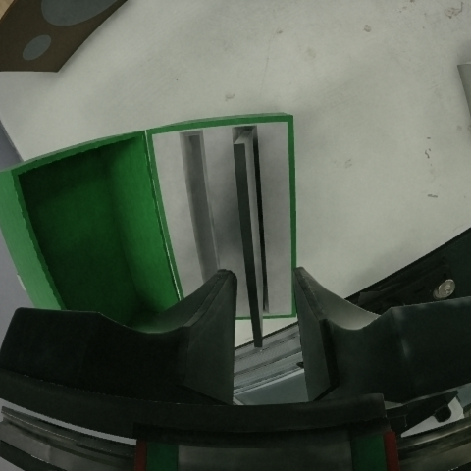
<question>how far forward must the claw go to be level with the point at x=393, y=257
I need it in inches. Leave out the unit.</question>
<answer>3.4</answer>
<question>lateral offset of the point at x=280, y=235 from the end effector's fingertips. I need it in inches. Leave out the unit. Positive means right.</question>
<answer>0.5</answer>
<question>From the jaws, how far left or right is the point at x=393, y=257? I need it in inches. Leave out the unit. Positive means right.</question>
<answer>5.7</answer>
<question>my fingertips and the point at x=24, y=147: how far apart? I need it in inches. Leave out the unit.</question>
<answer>12.1</answer>
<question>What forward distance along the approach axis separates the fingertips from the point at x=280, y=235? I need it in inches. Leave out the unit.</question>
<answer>1.3</answer>
